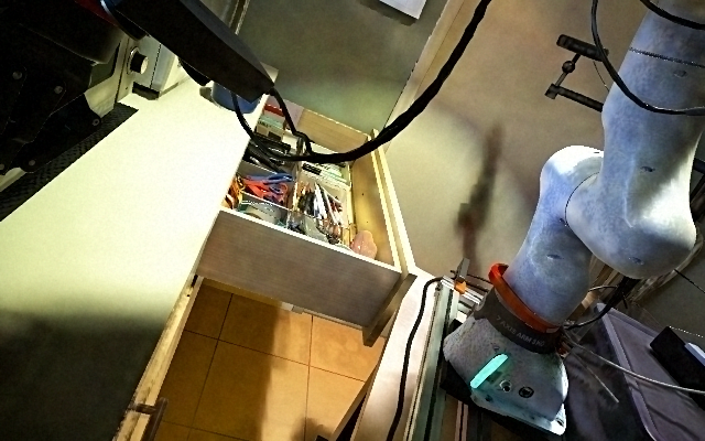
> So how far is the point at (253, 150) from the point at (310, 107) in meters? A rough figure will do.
~0.4 m.
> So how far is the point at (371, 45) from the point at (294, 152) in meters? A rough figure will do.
~0.4 m.
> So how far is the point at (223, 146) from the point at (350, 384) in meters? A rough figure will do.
~1.2 m.
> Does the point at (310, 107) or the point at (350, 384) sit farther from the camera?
The point at (350, 384).
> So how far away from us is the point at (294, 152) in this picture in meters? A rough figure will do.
~1.3 m.
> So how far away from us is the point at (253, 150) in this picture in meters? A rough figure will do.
~1.2 m.
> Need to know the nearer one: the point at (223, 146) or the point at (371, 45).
The point at (223, 146).
